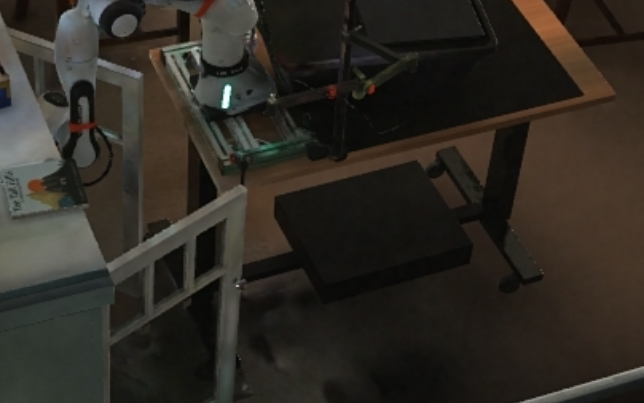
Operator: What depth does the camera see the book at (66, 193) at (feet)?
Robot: 13.1 ft.
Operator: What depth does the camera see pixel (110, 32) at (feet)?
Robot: 13.6 ft.
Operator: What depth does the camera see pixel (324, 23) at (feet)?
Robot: 15.1 ft.
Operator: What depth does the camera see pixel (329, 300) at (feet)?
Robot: 16.8 ft.
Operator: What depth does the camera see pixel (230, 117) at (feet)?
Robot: 15.0 ft.
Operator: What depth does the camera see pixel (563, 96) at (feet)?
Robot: 15.7 ft.
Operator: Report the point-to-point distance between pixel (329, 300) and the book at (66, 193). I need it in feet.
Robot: 4.3 ft.
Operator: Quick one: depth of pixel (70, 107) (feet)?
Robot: 14.0 ft.
